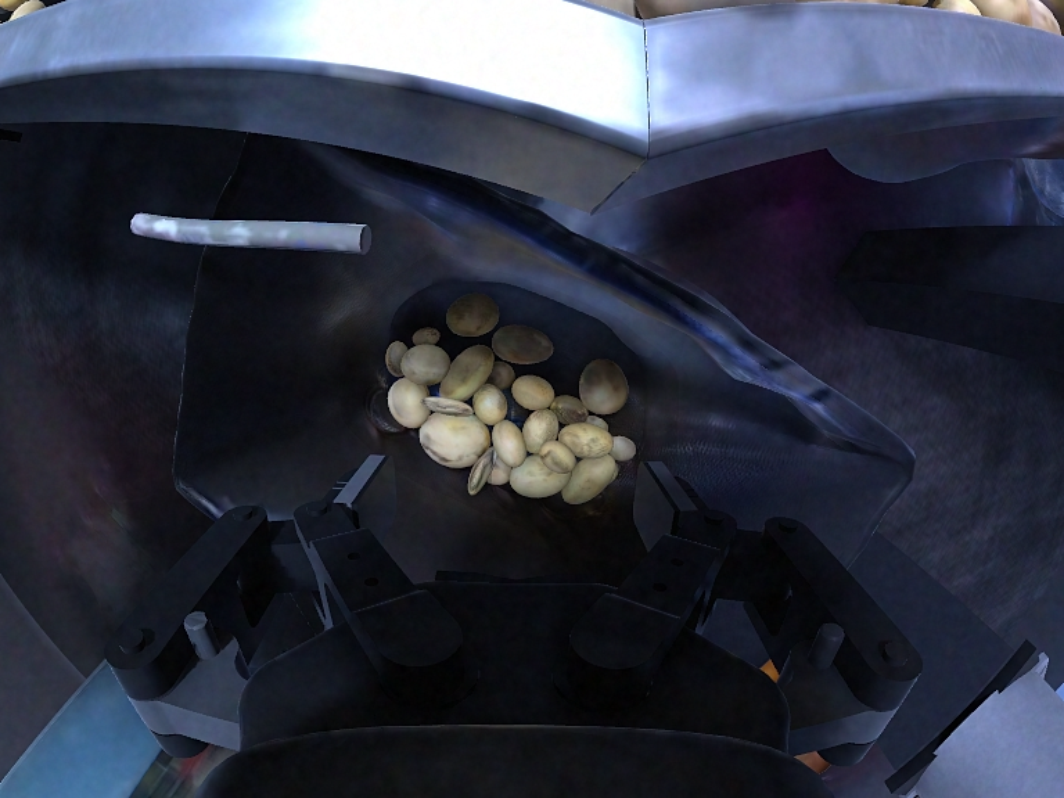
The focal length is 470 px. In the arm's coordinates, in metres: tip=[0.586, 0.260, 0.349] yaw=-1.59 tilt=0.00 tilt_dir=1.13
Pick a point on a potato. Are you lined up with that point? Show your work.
Potato: pixel (496, 410)
Going straight down, the gripper lands at: (518, 354)
Gap right in the picture: about -0.019 m
Gap up in the picture: about -0.055 m
Picture right, in the arm's axes = (cos(yaw), sin(yaw)) = (cos(-1.59), sin(-1.59)) = (-0.019, -1.000)
Picture up, in the arm's axes = (-sin(yaw), cos(yaw)) = (1.000, -0.019)
Move = gap right * picture right + gap up * picture up = -0.019 * (-0.019, -1.000) + (-0.055) * (1.000, -0.019) = (-0.055, 0.020) m
New position = tip + move = (0.586, 0.260) + (-0.055, 0.020) = (0.531, 0.280) m
Length of the move = sqrt((-0.055)^2 + 0.020^2) = 0.059 m
Lined up (within 0.02 m)? 0.059 >= 0.02, so no
